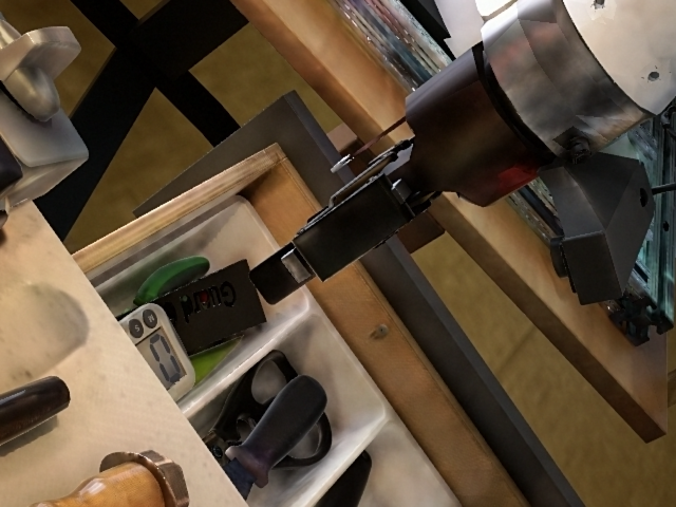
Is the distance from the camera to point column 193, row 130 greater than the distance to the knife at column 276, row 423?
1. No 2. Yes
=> 2
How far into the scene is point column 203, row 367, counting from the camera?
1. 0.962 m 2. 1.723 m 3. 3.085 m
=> 1
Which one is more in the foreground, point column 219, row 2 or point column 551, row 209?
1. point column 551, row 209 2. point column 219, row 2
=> 1
